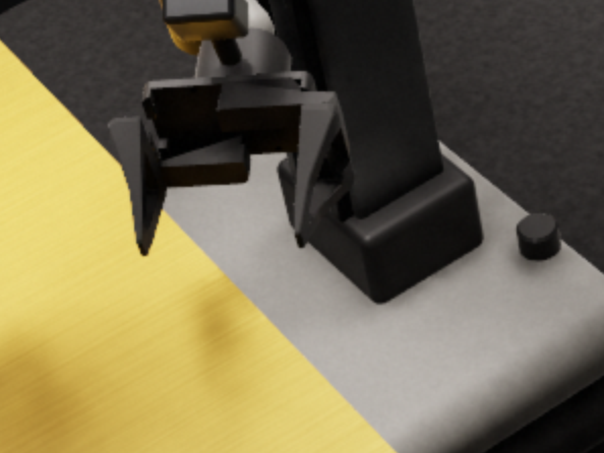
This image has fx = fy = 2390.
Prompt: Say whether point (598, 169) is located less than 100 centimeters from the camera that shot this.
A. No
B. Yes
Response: A

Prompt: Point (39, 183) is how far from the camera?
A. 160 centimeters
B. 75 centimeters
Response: A

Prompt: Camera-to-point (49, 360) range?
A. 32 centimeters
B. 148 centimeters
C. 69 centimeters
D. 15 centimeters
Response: B

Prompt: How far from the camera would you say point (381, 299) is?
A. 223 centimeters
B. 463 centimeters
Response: A

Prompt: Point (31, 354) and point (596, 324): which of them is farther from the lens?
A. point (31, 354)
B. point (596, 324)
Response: B

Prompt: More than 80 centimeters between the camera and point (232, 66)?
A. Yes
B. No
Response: A

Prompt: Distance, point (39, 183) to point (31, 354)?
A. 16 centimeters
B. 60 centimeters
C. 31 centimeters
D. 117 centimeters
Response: A

